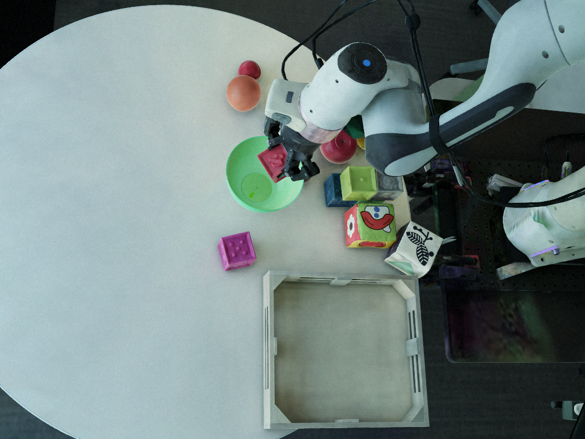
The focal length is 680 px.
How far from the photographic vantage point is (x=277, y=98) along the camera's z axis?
1078 millimetres

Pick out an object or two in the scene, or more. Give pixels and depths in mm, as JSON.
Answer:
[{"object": "dark blue toy block", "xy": [335, 198], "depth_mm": 1341}, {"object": "box", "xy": [363, 364], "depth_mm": 1308}, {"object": "magenta toy block", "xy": [242, 254], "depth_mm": 1267}]

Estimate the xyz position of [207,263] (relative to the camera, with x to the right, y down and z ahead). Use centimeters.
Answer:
(-16.3, 8.5, 129.8)

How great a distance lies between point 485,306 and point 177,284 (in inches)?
26.00

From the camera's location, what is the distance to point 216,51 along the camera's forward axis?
1.437m

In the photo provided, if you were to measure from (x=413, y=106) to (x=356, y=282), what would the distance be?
0.442 meters

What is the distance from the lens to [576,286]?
1.513m

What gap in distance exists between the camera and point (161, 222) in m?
1.300

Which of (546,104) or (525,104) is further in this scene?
(546,104)

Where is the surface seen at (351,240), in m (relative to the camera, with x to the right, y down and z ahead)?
(0.116, 0.042, 1.344)

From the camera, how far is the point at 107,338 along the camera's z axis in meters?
1.214

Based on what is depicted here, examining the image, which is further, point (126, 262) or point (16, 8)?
point (16, 8)

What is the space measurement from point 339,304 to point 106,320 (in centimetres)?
44.1

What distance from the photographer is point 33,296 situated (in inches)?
47.44

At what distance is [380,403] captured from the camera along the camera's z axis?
1.294 m

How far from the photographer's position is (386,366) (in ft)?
4.325

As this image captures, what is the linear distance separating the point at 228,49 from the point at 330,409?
30.17 inches

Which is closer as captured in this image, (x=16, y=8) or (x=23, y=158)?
(x=23, y=158)
